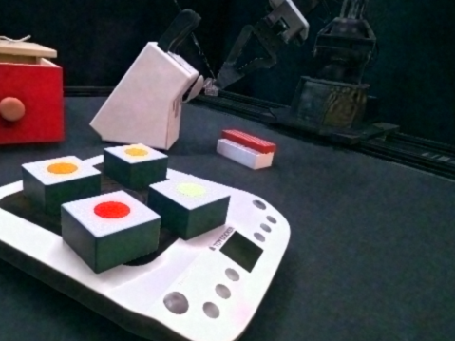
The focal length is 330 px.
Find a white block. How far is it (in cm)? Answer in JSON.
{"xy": [154, 113], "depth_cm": 41.9}
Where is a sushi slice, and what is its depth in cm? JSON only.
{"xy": [70, 179], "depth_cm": 19.8}
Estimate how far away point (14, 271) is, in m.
0.20
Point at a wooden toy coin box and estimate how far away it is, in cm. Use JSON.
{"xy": [28, 85], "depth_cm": 36.4}
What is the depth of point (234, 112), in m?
0.76
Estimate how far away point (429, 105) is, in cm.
69.0
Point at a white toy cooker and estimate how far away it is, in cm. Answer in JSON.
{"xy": [237, 273], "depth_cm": 17.8}
